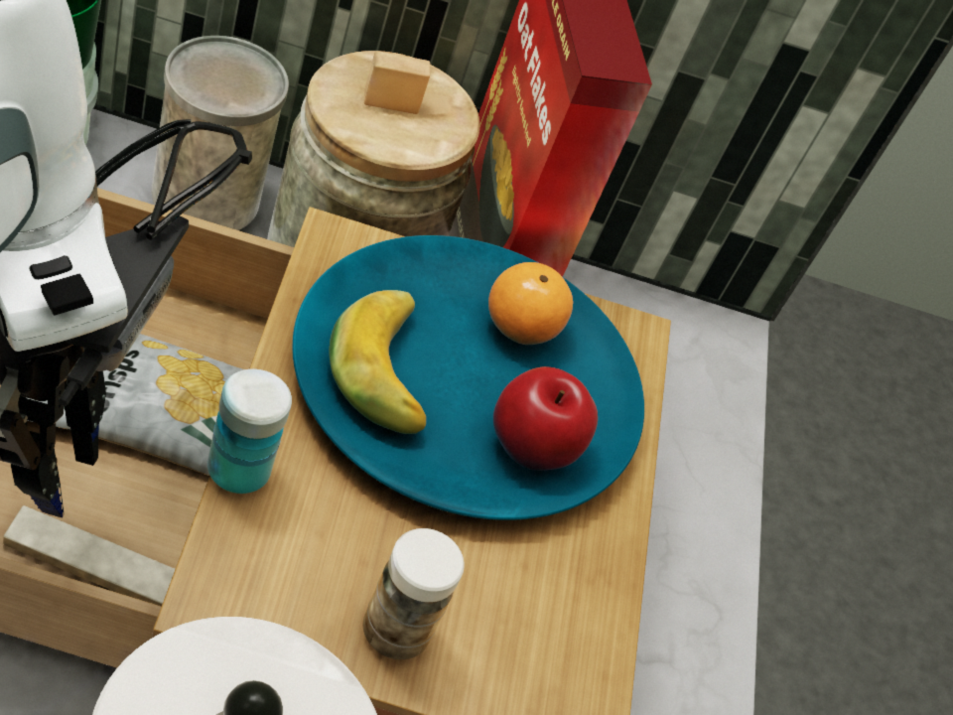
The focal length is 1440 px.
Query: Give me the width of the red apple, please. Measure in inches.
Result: 2.7 in
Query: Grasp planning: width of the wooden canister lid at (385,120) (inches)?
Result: 5.6 in
